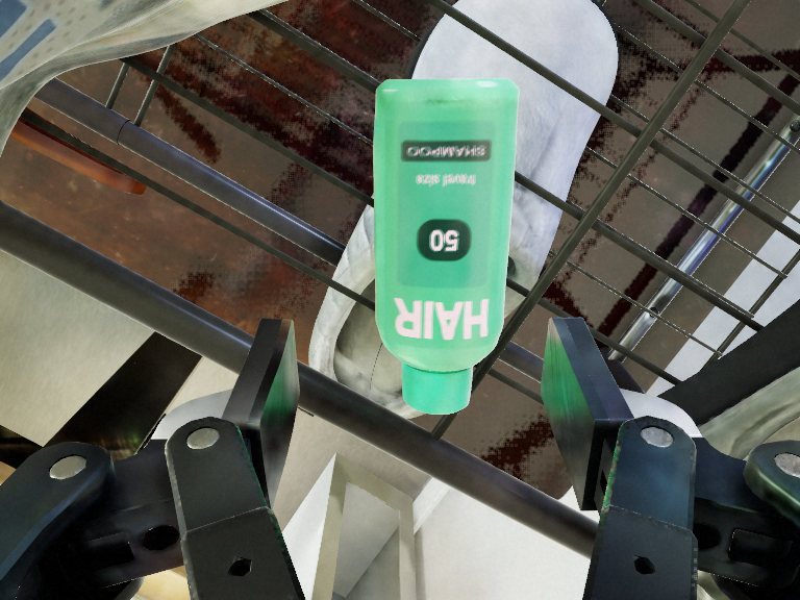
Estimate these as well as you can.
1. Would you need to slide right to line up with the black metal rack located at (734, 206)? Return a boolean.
True
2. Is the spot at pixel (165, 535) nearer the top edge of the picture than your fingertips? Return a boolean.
False.
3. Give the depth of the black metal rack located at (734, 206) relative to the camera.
18.9 inches.
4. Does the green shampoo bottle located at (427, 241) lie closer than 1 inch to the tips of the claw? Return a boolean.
False
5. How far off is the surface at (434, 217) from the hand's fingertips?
1.6 inches.
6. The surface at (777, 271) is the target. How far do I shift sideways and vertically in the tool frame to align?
Right 8.7 inches and down 3.3 inches.
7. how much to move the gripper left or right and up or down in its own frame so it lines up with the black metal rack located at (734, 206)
Right 9.9 inches and down 3.3 inches.
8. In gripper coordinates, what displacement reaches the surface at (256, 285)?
Left 5.0 inches, down 6.4 inches and forward 13.8 inches.
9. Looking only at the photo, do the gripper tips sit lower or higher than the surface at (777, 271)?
Lower.
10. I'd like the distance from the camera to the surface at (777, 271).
14.8 inches.
